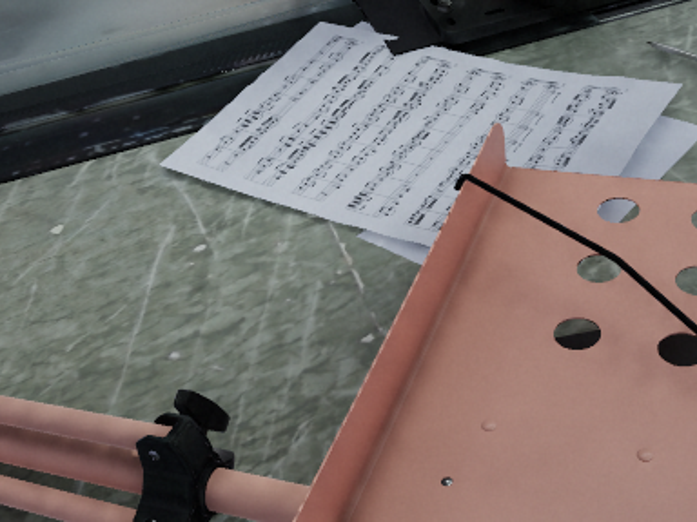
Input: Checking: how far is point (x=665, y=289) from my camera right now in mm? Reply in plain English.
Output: From the look of it, point (x=665, y=289) is 473 mm from the camera.
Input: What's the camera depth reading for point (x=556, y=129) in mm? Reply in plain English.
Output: From the viewpoint of this photo, point (x=556, y=129) is 735 mm away.
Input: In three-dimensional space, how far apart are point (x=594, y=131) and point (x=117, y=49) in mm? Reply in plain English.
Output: A string stretched from point (x=594, y=131) to point (x=117, y=49) would measure 409 mm.
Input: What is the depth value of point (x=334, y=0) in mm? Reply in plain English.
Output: The camera sees point (x=334, y=0) at a depth of 921 mm.
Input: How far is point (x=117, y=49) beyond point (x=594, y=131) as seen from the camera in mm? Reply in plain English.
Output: The distance from the camera to point (x=117, y=49) minus the distance to point (x=594, y=131) comes out to 183 mm.
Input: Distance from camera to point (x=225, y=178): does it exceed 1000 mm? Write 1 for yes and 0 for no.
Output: 0
